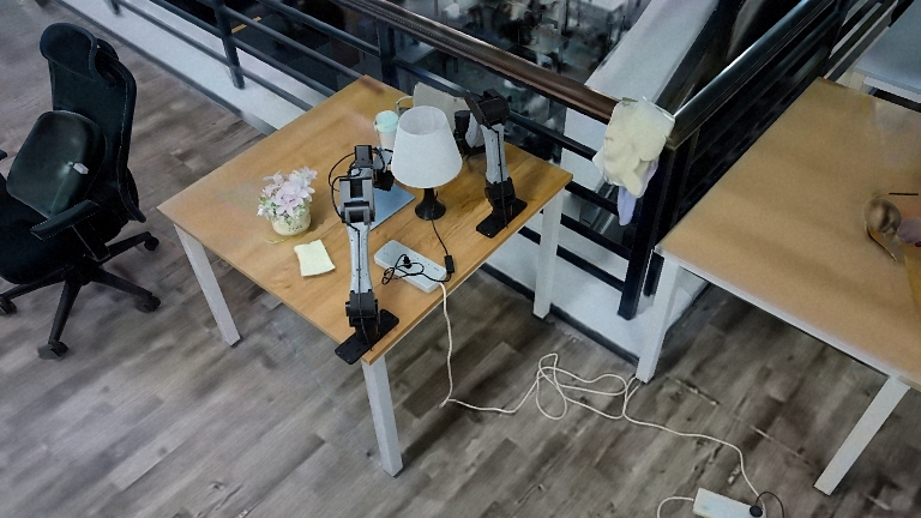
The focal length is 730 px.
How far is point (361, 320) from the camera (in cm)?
198.9
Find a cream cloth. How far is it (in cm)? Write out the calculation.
Position in the image: (638, 144)
Edges: (614, 184), (650, 100)
Size in the image = √((650 − 614)² + (184 − 100)²) = 91 px
True size ≈ 30.1 cm
Depth = focal length × true size ÷ size in the image = 730 × 30.1 ÷ 91 = 241.5 cm
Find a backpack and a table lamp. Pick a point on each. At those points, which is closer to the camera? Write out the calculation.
Backpack: pixel (55, 158), depth ≈ 283.4 cm
Table lamp: pixel (422, 152), depth ≈ 215.6 cm
Compare the depths: 215.6 < 283.4
Closer to the camera: table lamp
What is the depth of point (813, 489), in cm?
254.3
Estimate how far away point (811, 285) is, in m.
2.22
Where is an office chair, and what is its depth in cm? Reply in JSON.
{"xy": [79, 67], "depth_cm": 270.3}
